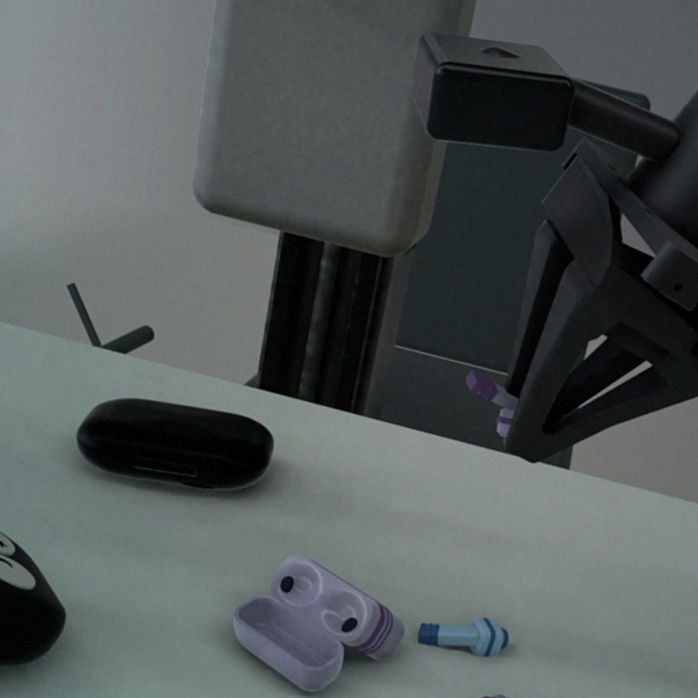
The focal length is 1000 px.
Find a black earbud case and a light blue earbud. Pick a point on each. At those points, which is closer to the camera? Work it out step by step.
Black earbud case: pixel (136, 441), depth ≈ 47.0 cm
Light blue earbud: pixel (486, 636), depth ≈ 40.6 cm
Compare the depths: 40.6 < 47.0
Closer: light blue earbud
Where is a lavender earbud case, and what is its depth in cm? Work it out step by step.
Pixel: (328, 607)
Edge pixels: (283, 674), (349, 584)
Size in pixels = √((349 - 283)² + (674 - 584)²) = 112 px
Physical size ≈ 4.0 cm
Depth = focal length · physical size / size in pixels = 1000 · 4.0 / 112 = 35.7 cm
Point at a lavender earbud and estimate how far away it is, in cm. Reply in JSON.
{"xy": [485, 385], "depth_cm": 36.1}
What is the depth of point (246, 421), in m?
0.510
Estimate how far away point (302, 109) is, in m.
0.685
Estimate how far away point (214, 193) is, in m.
0.711
